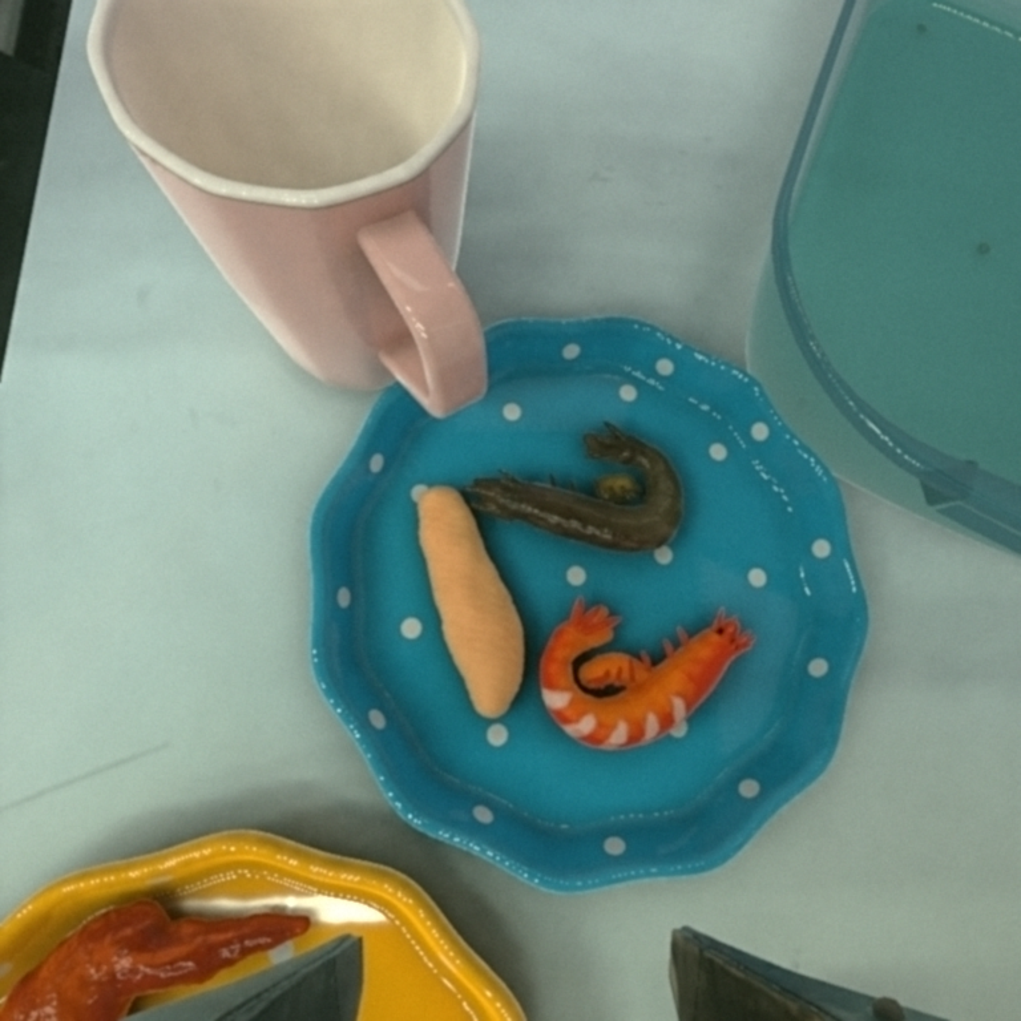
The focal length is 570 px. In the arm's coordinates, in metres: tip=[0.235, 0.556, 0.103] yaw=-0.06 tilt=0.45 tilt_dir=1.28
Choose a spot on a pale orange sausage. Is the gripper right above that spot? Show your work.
Pale orange sausage: at (489, 628)
Going straight down, the gripper lands at: (481, 795)
Gap right in the image ~ 0.001 m
Gap up in the image ~ 0.054 m
Image right, in the arm's axes = (cos(yaw), sin(yaw)) = (cos(-0.06), sin(-0.06)) = (0.998, -0.060)
Image up, in the arm's axes = (-sin(yaw), cos(yaw)) = (0.060, 0.998)
Move = gap right * image right + gap up * image up = 0.001 * (0.998, -0.060) + 0.054 * (0.060, 0.998) = (0.004, 0.054) m
Target = tip + move = (0.235, 0.556) + (0.004, 0.054) = (0.239, 0.610) m
Distance to move = sqrt(0.004**2 + 0.054**2) = 0.054 m
Lined up (within 0.02 m)? 0.054 >= 0.02, so no
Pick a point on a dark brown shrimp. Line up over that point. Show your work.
Dark brown shrimp: at (547, 503)
Going straight down, the gripper lands at: (481, 795)
Gap right in the image ~ 0.021 m
Gap up in the image ~ 0.097 m
Image right, in the arm's axes = (cos(yaw), sin(yaw)) = (cos(-0.06), sin(-0.06)) = (0.998, -0.060)
Image up, in the arm's axes = (-sin(yaw), cos(yaw)) = (0.060, 0.998)
Move = gap right * image right + gap up * image up = 0.021 * (0.998, -0.060) + 0.097 * (0.060, 0.998) = (0.027, 0.096) m
Target = tip + move = (0.235, 0.556) + (0.027, 0.096) = (0.262, 0.652) m
Distance to move = sqrt(0.027**2 + 0.096**2) = 0.100 m
Already lined up (within 0.02 m)? 0.100 >= 0.02, so no
